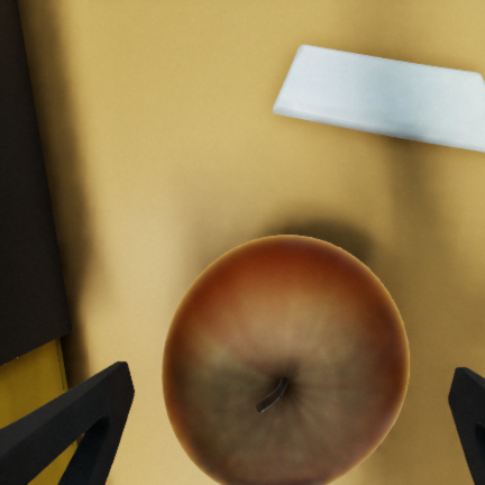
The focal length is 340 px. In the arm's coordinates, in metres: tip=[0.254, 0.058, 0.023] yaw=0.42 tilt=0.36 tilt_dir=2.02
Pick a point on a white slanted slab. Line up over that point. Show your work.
White slanted slab: at (420, 106)
Spot straight below the gripper: (290, 332)
Error right in the image ≈ 0.053 m
Error up in the image ≈ 0.097 m
Image right, in the arm's axes = (cos(yaw), sin(yaw)) = (cos(0.42), sin(0.42)) = (0.913, 0.408)
Image up, in the arm's axes = (-sin(yaw), cos(yaw)) = (-0.408, 0.913)
Move = error right · image right + error up · image up = 0.053 · (0.913, 0.408) + 0.097 · (-0.408, 0.913) = (0.009, 0.110) m
New position = tip + move = (0.254, 0.058) + (0.009, 0.110) = (0.263, 0.168) m
Length of the move = √(0.009² + 0.110²) = 0.110 m
Lined up to begin with (within 0.02 m)? 0.110 ≥ 0.02, so no
